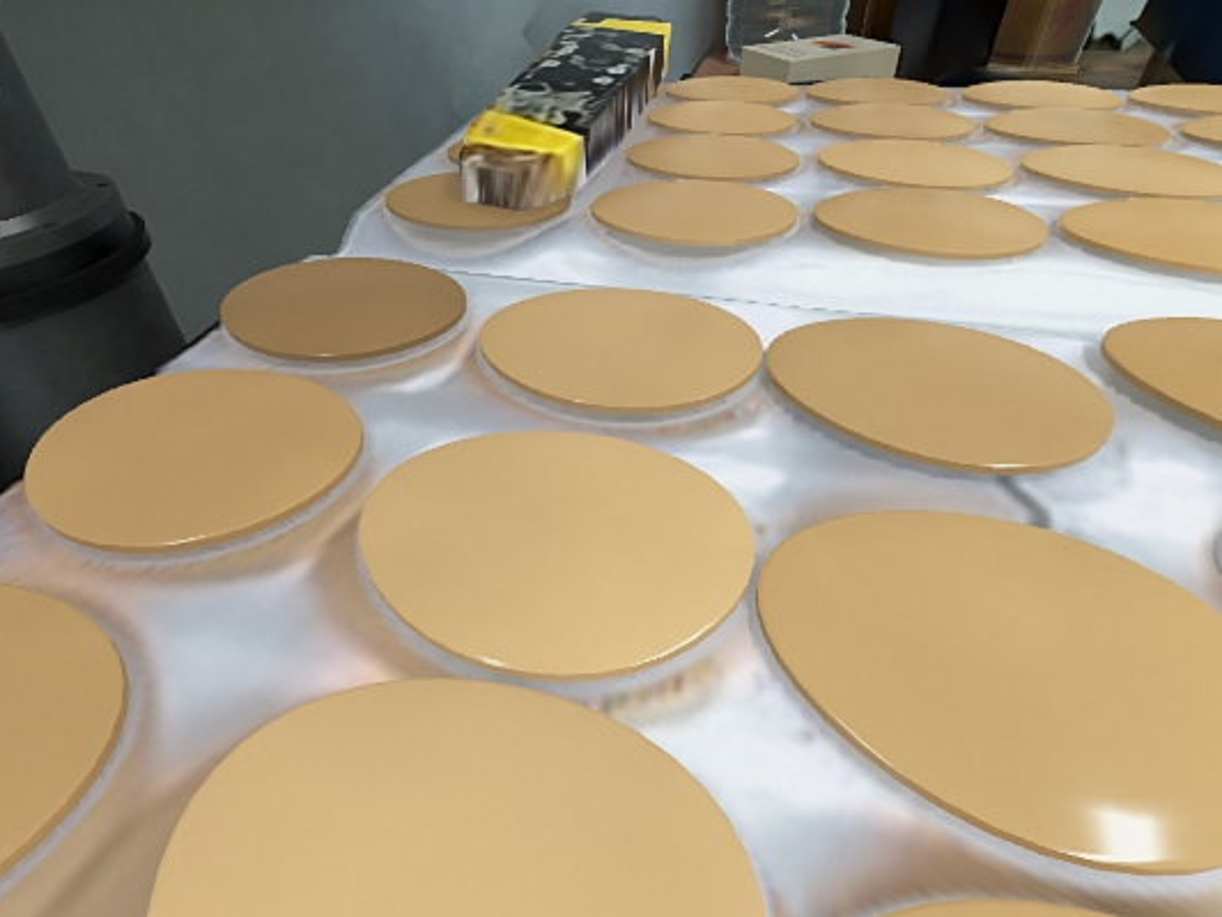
Q1. Tell me the width of the tan lens @ (x=483, y=571) in the real world. Give it in cm. A rough figure will do.
A1. about 5 cm

Q2. What's the depth to the tan lens @ (x=483, y=571) (cm)? A rough figure will do.
A2. about 8 cm

